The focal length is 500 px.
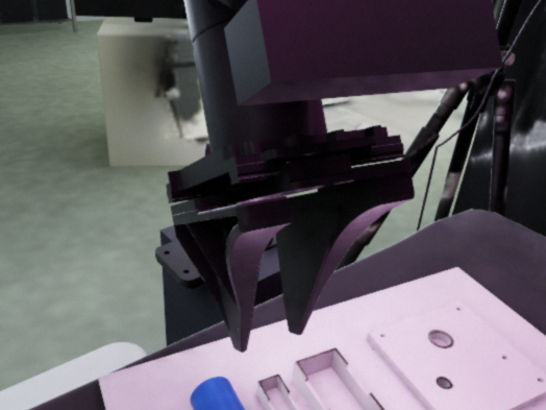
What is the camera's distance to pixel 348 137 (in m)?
0.22

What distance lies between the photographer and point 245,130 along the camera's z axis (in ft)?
0.71

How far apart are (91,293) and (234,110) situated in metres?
1.48

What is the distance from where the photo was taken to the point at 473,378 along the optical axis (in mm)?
410

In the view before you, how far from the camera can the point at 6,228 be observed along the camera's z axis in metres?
1.81

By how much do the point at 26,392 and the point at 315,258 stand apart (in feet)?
3.11

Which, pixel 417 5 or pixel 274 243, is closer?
pixel 417 5

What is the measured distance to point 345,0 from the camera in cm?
14.8

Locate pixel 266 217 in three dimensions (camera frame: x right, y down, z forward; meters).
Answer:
(-0.003, 0.005, 0.184)

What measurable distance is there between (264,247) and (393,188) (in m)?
0.06

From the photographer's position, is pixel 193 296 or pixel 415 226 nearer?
pixel 193 296

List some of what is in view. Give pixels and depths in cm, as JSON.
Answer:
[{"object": "large blue cylinder", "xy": [208, 405], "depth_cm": 34.4}]

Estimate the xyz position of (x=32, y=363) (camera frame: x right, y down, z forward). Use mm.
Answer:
(-638, 421, 1307)

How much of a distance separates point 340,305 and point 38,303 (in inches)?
51.01

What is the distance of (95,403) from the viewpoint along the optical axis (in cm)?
38.1

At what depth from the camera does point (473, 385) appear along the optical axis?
1.325 ft

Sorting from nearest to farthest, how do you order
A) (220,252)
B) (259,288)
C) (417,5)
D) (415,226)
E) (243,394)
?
(417,5) → (220,252) → (243,394) → (259,288) → (415,226)

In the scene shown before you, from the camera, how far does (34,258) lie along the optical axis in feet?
5.52
